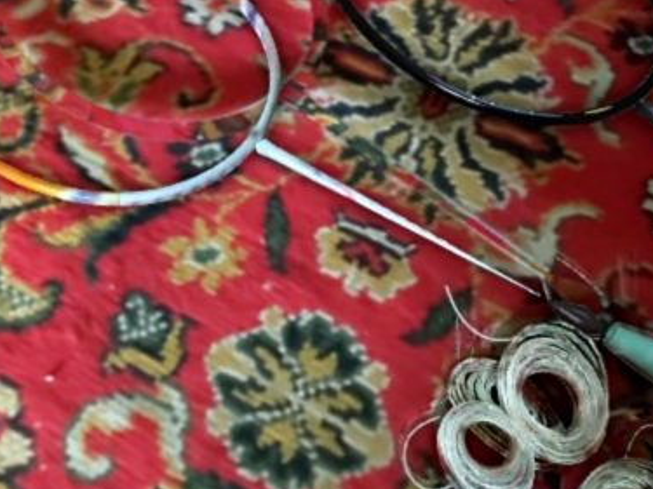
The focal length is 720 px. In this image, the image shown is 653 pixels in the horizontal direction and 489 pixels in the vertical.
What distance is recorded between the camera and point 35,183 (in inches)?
14.76

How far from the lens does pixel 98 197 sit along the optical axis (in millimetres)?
378

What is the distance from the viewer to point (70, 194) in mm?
376

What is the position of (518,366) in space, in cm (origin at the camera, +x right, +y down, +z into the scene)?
(8.6, 5.7, 36.7)

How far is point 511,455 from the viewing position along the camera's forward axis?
0.355 m

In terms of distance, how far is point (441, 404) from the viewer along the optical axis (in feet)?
1.183

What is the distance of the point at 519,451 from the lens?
1.150 feet

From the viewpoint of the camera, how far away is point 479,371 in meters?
0.378

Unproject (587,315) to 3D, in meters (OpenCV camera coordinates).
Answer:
(0.124, 0.034, 0.386)

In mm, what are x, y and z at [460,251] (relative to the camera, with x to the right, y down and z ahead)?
(66, 2, 398)

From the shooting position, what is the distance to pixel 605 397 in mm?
371

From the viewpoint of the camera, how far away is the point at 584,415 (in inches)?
14.13
